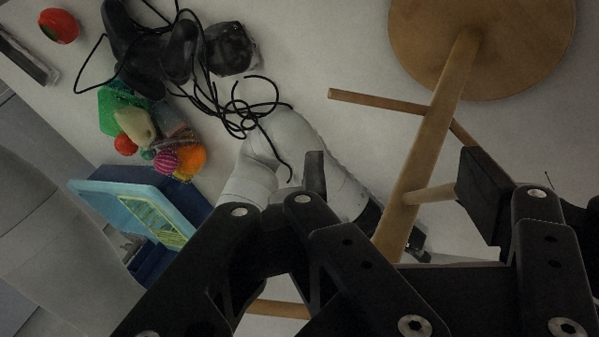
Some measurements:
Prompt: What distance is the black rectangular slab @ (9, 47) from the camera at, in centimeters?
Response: The estimated depth of the black rectangular slab @ (9, 47) from the camera is 83.8 centimetres.

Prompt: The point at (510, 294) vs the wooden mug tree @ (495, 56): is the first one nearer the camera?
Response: Yes

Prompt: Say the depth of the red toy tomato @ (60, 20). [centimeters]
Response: The range from the camera to the red toy tomato @ (60, 20) is 66.3 centimetres.

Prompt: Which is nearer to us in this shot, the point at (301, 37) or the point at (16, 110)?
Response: Depth-wise, of the point at (301, 37) and the point at (16, 110), the nearer is the point at (301, 37).

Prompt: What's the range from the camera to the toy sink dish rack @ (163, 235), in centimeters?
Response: From the look of it, the toy sink dish rack @ (163, 235) is 101.4 centimetres from the camera.

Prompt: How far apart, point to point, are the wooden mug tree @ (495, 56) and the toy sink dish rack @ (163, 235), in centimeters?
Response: A string stretched from the wooden mug tree @ (495, 56) to the toy sink dish rack @ (163, 235) would measure 84.7 centimetres.

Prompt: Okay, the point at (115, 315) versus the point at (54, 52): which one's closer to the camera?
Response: Measured from the camera, the closer of the point at (115, 315) and the point at (54, 52) is the point at (115, 315).

